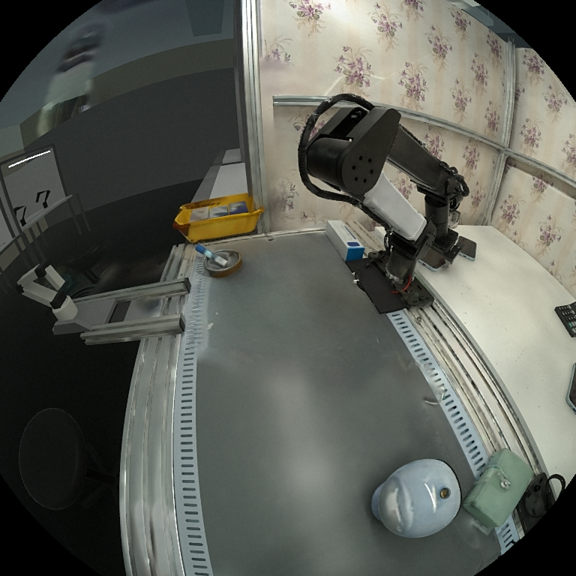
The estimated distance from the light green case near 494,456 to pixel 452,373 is 166 millimeters.
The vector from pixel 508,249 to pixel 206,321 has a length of 1060 millimeters.
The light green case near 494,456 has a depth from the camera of 177 millimeters.
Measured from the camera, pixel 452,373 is 315 millimeters away.
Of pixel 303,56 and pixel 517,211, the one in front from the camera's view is pixel 303,56.
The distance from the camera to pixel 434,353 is 343 millimeters.
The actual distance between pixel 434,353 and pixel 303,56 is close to 746 millimeters.
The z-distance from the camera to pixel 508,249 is 628 millimeters.
